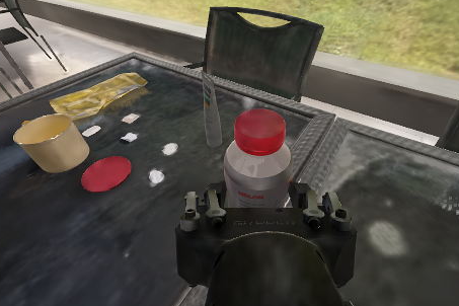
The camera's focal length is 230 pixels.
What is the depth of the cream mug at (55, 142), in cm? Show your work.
Real size ≈ 12.1 cm
Edge pixels: (32, 119), (77, 165)
Size in the image = sqrt((77 - 32)^2 + (165 - 119)^2) = 64 px
Depth = focal length * real size / size in the image = 230 * 12.1 / 64 = 43.5 cm
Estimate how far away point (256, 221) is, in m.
0.12
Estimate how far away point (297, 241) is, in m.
0.09
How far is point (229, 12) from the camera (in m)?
0.89
